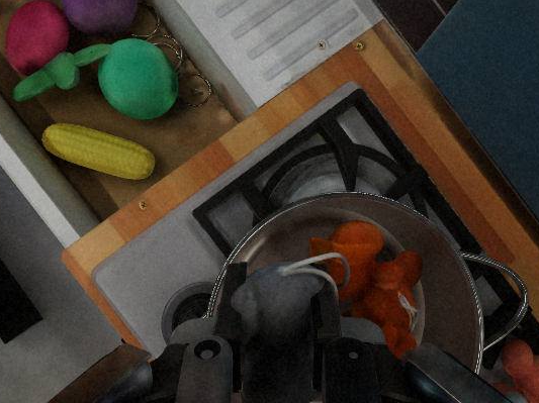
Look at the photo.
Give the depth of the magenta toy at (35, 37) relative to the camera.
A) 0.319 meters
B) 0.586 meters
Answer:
A
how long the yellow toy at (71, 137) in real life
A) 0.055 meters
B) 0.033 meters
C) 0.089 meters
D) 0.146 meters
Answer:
C
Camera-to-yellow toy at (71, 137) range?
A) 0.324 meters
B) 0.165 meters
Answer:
A
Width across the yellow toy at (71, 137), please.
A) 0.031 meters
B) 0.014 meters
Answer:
A
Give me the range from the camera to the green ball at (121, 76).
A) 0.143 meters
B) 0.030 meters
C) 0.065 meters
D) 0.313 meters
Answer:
D
